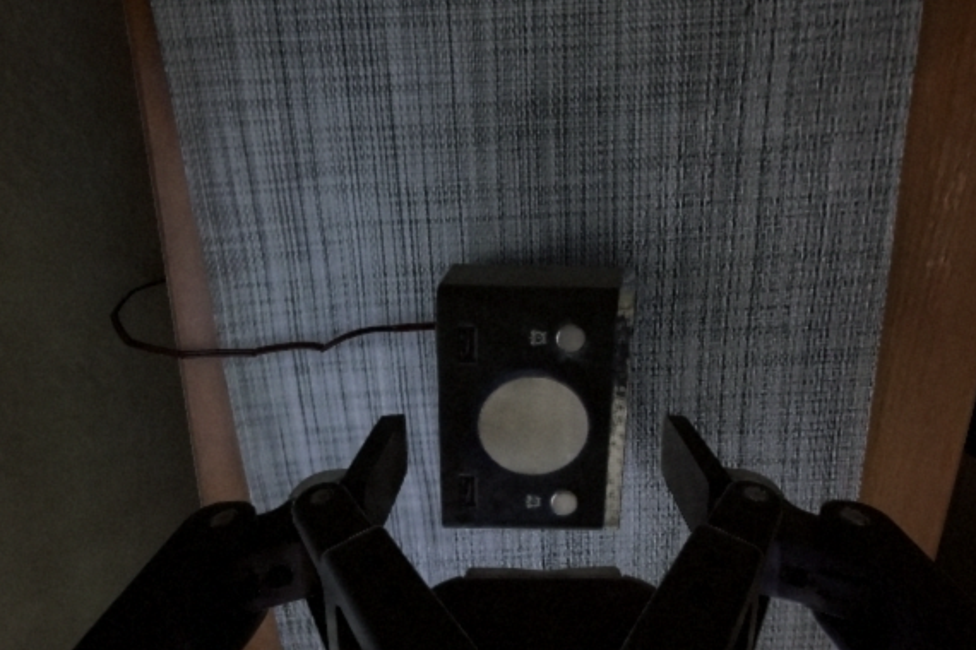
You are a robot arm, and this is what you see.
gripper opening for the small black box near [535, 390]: 0.068m.
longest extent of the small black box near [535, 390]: 0.103m.
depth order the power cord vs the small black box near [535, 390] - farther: The power cord.
